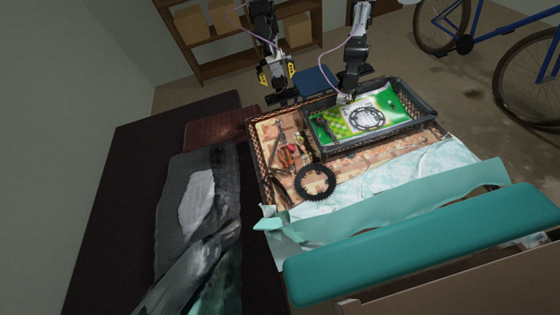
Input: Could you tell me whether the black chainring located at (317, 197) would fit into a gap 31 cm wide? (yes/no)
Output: yes
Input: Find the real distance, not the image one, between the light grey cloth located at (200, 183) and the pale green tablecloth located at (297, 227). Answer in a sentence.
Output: That's roughly 67.9 cm.
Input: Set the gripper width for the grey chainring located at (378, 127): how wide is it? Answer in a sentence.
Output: It measures about 16.6 cm.
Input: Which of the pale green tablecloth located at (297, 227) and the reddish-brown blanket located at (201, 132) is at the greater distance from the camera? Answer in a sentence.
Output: I think the reddish-brown blanket.
